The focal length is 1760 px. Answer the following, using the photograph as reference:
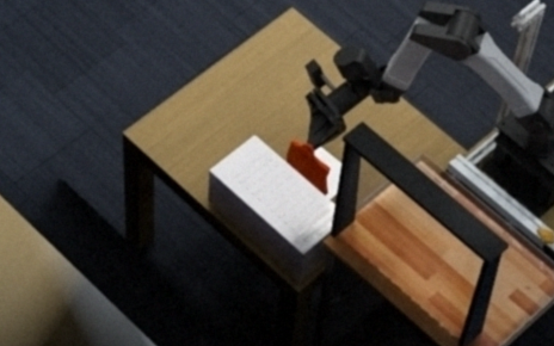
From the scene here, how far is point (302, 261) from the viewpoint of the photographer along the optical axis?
3.653 meters

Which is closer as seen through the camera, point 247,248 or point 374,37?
point 247,248

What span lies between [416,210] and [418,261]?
0.407 ft

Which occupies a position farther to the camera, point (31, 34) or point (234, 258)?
point (31, 34)

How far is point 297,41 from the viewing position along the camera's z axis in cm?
408.5

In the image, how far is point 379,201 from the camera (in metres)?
3.679

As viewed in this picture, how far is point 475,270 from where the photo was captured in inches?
141.71

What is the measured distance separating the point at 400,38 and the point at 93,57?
0.810m

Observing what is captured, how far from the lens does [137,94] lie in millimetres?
4523

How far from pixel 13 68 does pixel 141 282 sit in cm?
72.0

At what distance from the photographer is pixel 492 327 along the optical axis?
3.528 m

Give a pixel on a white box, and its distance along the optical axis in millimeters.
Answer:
(287, 196), 3702 millimeters

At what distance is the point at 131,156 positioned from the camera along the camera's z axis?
3957mm

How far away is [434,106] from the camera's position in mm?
4555

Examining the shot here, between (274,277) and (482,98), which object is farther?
(482,98)

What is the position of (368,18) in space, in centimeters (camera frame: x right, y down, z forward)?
(24.3, -41.2, 470.5)

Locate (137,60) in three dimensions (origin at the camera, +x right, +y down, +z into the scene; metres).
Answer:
(-0.362, -0.294, 4.584)

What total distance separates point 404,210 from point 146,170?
66.1cm
